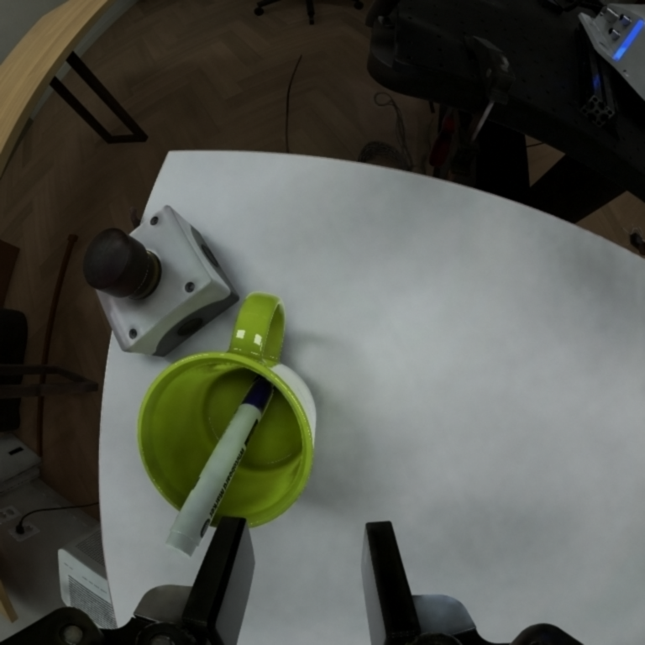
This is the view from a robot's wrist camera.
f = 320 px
Query: Could you estimate how far pixel 93,280 is from the camera?
Result: About 13.5 centimetres.
Query: What is the fingertip distance to the white marker at 215,476?
Result: About 7.2 centimetres.
Query: In order to align with pixel 93,280, should the arm translate left or right?
Result: Left.
Query: Looking at this frame, should the TCP go left to align with pixel 480,43?
Result: No.
Query: How much lateral travel brings the tool tip in line with pixel 465,233?
Result: Right: 12.5 centimetres.
Query: Identify whether the end effector should move up or down in the wrist image to point at pixel 465,233.
Result: Up.
Query: Please estimate how far pixel 480,43 lies ahead of the gripper tips along its pointing axis.
Result: About 13.9 centimetres.
